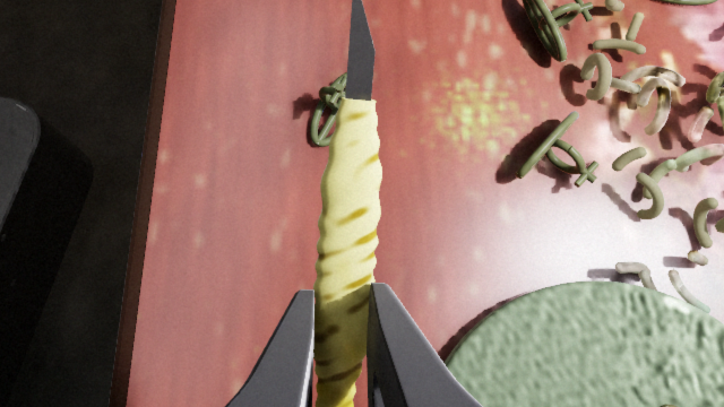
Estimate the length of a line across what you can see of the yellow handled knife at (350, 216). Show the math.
Physical size ~ 1.0 cm
Edge pixels: (320, 214), (379, 219)
Size in the image = sqrt((379 - 320)**2 + (219 - 214)**2) = 59 px
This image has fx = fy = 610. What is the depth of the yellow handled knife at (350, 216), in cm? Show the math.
Distance = focal length * physical size / size in the image = 610 * 1.0 / 59 = 10.3 cm
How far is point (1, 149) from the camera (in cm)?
74.1
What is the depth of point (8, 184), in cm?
72.7
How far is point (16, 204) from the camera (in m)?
0.729
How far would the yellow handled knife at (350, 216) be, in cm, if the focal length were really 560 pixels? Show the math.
Distance = focal length * physical size / size in the image = 560 * 1.0 / 59 = 9.5 cm
